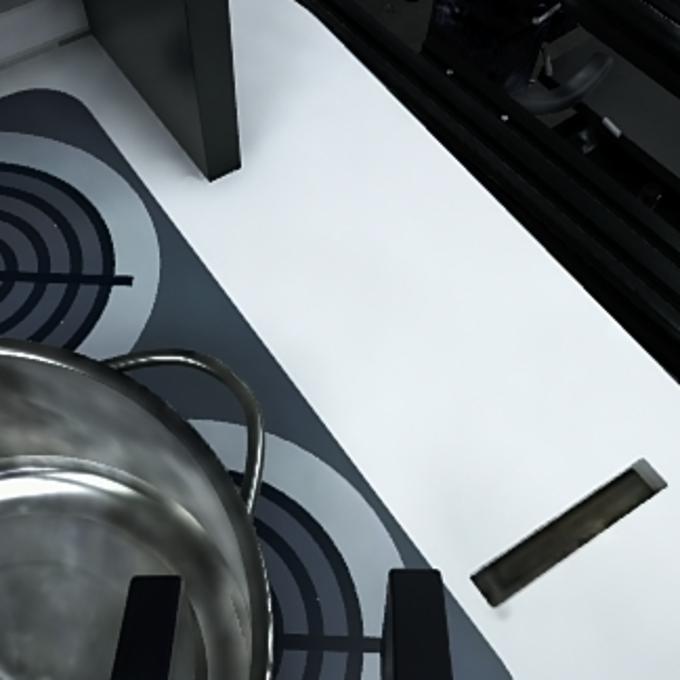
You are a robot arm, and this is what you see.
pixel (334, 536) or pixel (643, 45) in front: pixel (334, 536)
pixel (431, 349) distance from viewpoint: 8.4 inches
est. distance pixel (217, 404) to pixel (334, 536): 2.0 inches
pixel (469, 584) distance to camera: 6.9 inches
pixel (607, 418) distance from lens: 8.0 inches
